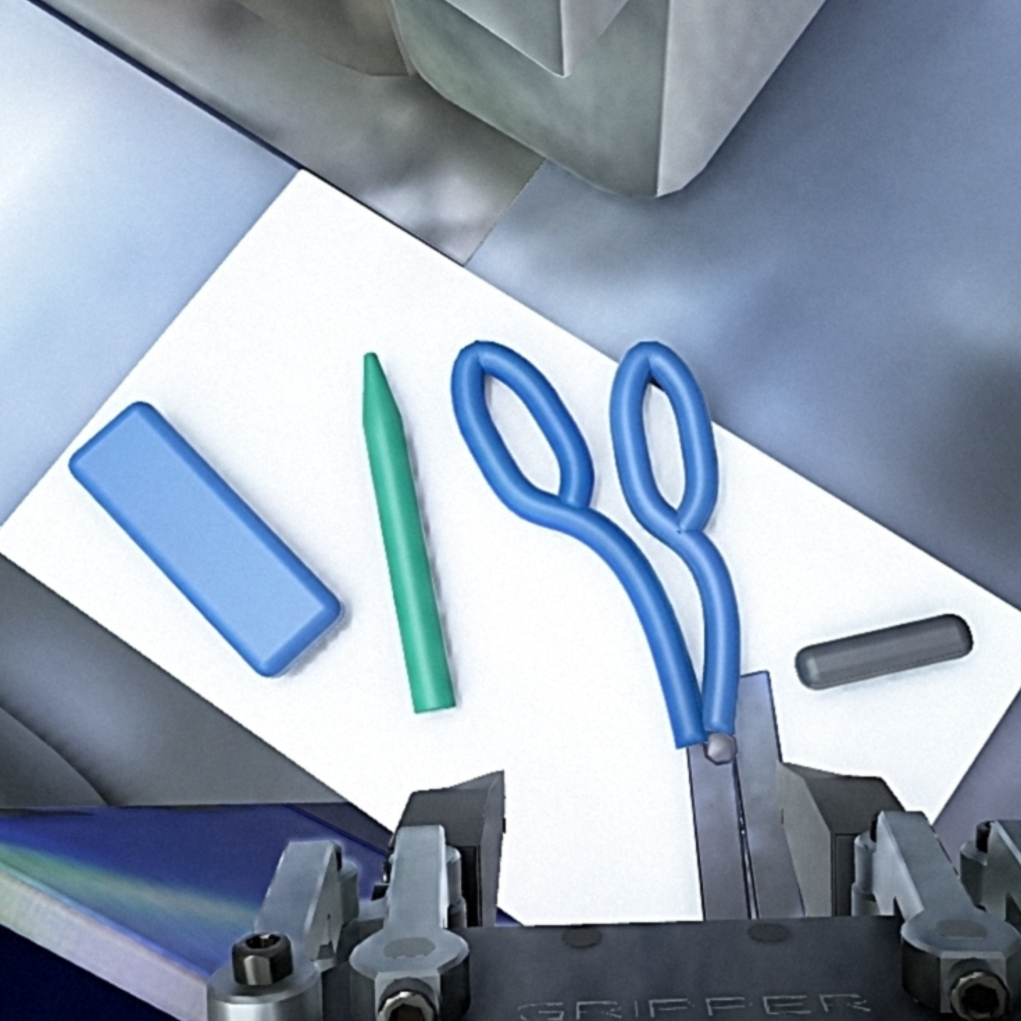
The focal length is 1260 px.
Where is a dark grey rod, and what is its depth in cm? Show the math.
Pixel: (864, 656)
Opposite edges: (796, 672), (970, 632)
Span in pixels = √((970 - 796)² + (672 - 632)²) = 179 px
Actual span ≈ 3.7 cm
Distance from the camera = focal length · actual span / span in pixels = 1260 · 3.7 / 179 = 26.0 cm
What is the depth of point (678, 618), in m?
0.27
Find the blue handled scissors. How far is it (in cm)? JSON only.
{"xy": [729, 732], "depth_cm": 25.7}
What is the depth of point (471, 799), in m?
0.19
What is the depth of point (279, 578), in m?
0.26
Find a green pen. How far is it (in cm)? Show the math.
Pixel: (397, 525)
Opposite edges: (368, 351), (435, 712)
Span in pixels = √((435 - 368)² + (712 - 351)²) = 367 px
Actual span ≈ 8.1 cm
Distance from the camera = focal length · actual span / span in pixels = 1260 · 8.1 / 367 = 27.8 cm
